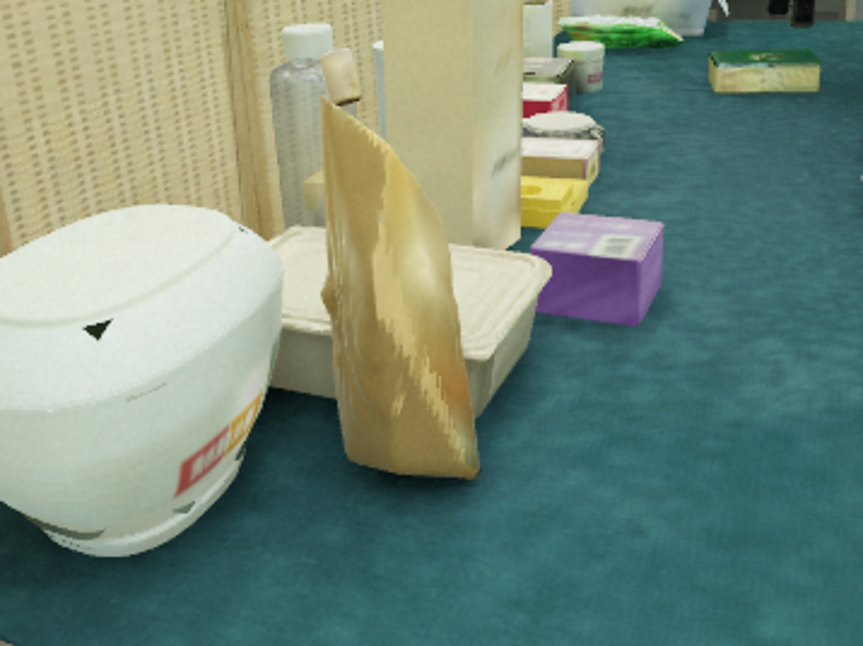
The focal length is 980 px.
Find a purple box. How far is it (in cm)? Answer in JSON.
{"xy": [623, 254], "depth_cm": 59.3}
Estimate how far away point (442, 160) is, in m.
0.674
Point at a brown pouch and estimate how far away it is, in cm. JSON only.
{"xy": [406, 430], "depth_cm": 43.6}
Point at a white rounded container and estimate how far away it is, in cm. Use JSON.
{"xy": [179, 314], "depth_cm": 40.1}
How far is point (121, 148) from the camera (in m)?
1.299
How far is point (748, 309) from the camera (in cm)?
61.2
